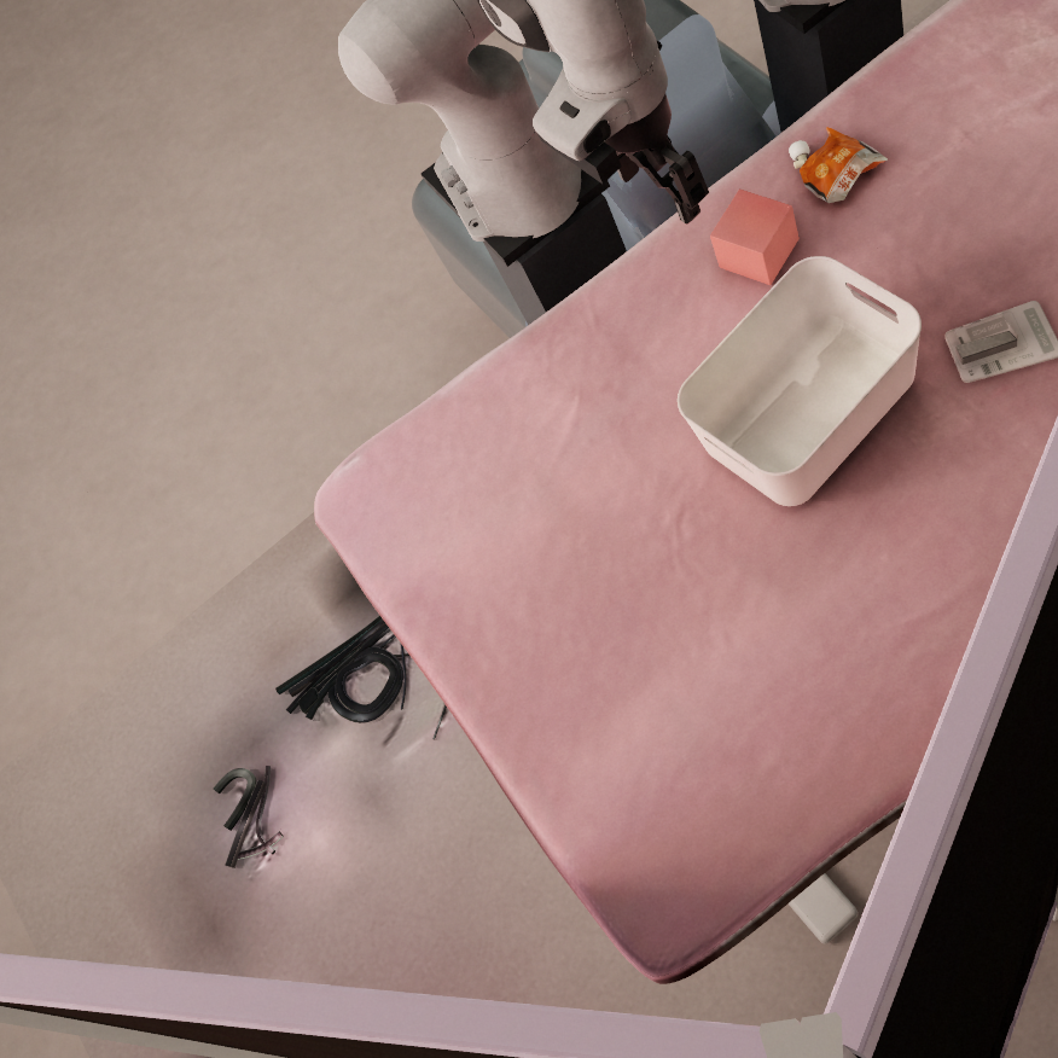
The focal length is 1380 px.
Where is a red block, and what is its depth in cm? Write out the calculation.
Position in the image: (742, 250)
Edge pixels: (741, 275), (768, 198)
Size in the image = sqrt((768 - 741)**2 + (275 - 198)**2) = 82 px
Actual size ~ 9.6 cm
Distance = focal length * actual size / size in the image = 1380 * 9.6 / 82 = 161.6 cm
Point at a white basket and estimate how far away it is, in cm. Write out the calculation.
Position in the image: (818, 361)
Edge pixels: (724, 465), (883, 287)
Size in the image = sqrt((883 - 724)**2 + (465 - 287)**2) = 239 px
Actual size ~ 25.7 cm
Distance = focal length * actual size / size in the image = 1380 * 25.7 / 239 = 148.4 cm
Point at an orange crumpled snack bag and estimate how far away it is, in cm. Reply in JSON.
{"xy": [831, 163], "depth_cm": 166.9}
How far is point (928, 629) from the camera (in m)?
1.42
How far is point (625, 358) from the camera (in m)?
1.66
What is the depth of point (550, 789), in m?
1.45
